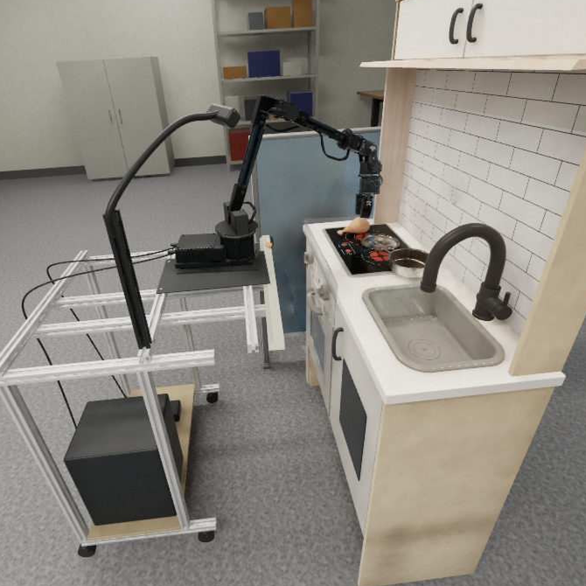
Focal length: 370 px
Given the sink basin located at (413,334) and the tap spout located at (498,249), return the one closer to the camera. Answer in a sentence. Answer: Measured from the camera, the closer of the sink basin located at (413,334) and the tap spout located at (498,249) is the tap spout.
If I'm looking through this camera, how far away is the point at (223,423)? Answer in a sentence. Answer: The point at (223,423) is at a depth of 129.6 cm.
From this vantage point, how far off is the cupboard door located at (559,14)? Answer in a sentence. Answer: The cupboard door located at (559,14) lies at roughly 44.3 cm from the camera.
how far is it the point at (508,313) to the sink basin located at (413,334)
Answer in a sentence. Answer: The 3D distance between the point at (508,313) and the sink basin located at (413,334) comes to 17.6 cm.
